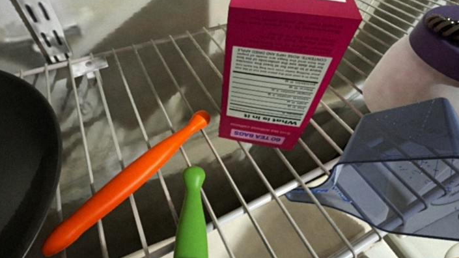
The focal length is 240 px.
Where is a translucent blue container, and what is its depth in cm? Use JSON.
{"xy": [443, 171], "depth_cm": 16.9}
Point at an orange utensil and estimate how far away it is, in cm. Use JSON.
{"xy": [98, 210], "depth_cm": 16.3}
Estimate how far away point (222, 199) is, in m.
1.087
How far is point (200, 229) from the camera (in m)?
0.156
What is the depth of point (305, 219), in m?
0.393
